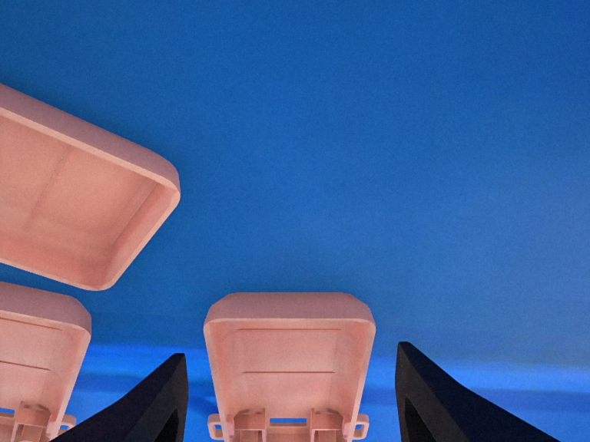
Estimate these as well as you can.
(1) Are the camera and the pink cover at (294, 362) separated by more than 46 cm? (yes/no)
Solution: No
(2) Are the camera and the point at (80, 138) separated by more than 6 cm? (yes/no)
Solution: Yes
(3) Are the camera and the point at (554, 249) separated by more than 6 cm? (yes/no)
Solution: Yes
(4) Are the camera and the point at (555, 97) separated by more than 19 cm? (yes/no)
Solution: No
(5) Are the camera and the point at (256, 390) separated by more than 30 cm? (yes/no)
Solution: No
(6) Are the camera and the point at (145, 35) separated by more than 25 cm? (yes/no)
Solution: No
